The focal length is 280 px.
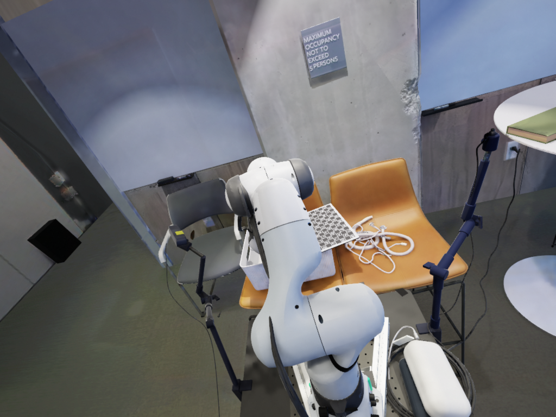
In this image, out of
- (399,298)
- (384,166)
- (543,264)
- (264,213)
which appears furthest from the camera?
(543,264)

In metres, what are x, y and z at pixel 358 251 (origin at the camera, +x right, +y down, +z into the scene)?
(0.360, 0.192, 1.260)

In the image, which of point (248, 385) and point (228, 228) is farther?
point (228, 228)

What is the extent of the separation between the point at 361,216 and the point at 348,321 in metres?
0.970

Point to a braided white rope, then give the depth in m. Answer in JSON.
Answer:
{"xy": [385, 246], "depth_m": 1.228}

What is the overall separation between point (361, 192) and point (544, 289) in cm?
123.9

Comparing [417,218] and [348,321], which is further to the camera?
[417,218]

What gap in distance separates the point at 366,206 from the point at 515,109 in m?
0.745

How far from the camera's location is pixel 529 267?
5.573 ft

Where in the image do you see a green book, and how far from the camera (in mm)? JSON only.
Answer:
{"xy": [535, 125], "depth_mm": 1018}

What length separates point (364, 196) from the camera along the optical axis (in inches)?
53.29

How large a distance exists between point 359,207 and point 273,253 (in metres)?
0.948

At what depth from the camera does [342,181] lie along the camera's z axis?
1.318m

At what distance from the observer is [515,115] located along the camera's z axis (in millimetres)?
1175

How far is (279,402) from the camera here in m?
0.811

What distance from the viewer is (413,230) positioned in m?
1.267

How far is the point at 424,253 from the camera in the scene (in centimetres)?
114.8

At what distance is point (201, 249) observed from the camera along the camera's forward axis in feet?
6.876

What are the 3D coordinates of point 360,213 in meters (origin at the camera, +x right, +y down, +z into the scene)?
(0.412, 0.026, 1.394)
